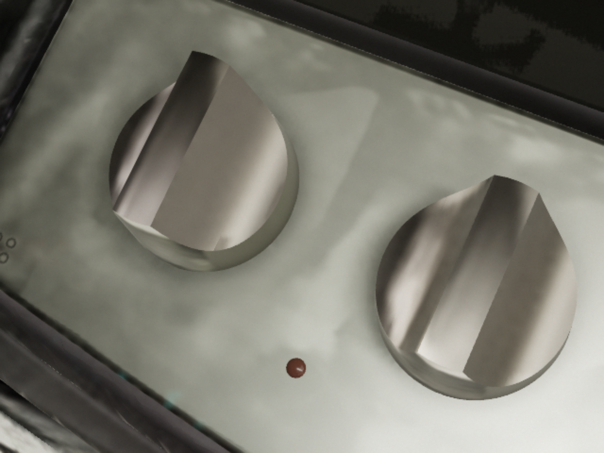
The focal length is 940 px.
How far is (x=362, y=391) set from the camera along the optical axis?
23.7 cm

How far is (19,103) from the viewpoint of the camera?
0.887 feet

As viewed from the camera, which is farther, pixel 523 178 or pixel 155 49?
pixel 155 49

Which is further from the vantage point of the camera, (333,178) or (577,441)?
(333,178)

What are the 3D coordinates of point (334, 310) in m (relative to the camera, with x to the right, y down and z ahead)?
(0.008, 0.022, 0.242)

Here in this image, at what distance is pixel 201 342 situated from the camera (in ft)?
0.81

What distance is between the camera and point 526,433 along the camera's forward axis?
229mm

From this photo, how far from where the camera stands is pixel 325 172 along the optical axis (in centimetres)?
25.1

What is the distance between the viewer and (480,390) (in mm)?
217

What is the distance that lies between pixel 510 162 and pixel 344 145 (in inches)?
1.71

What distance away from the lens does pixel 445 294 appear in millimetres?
201

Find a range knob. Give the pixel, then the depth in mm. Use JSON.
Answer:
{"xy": [469, 308], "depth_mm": 199}

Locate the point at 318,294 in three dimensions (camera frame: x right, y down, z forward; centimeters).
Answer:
(0.4, 1.8, 24.4)

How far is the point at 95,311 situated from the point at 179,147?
60mm

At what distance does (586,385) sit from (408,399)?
0.04 m

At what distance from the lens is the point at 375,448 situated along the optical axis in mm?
233

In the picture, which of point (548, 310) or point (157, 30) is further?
point (157, 30)

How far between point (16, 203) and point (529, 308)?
5.57 inches
